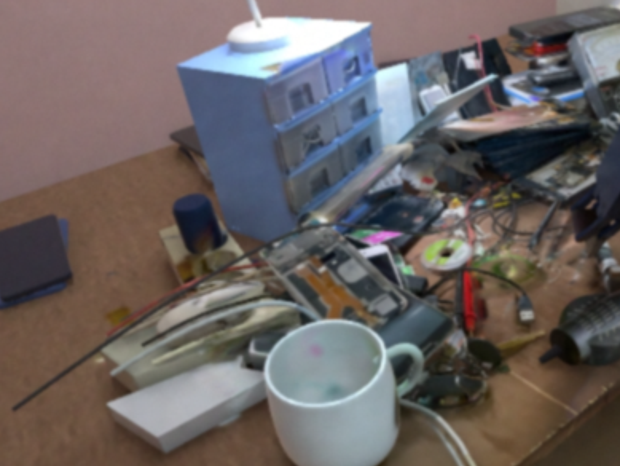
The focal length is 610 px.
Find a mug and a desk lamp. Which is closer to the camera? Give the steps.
Mug: pixel (332, 418), depth ~ 39.6 cm
Desk lamp: pixel (254, 42), depth ~ 61.9 cm
Depths: 39.6 < 61.9
Answer: mug
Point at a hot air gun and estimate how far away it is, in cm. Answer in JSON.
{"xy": [608, 315], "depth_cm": 50.5}
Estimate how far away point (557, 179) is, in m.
0.731
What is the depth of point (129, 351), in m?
0.535
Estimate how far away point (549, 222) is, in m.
0.665
